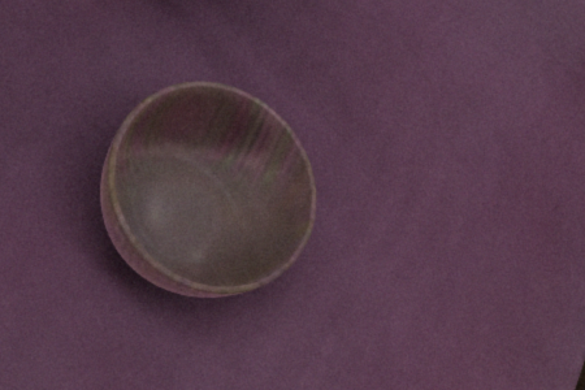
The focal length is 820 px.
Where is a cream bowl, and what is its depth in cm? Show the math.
Position in the image: (183, 157)
Opposite edges: (100, 189), (315, 189)
Size in the image = 315 - 100 = 215 px
Physical size ≈ 12.2 cm
Distance = focal length * physical size / size in the image = 820 * 12.2 / 215 = 46.5 cm
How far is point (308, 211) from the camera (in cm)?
47.5
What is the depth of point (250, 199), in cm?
50.5
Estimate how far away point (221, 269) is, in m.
0.475
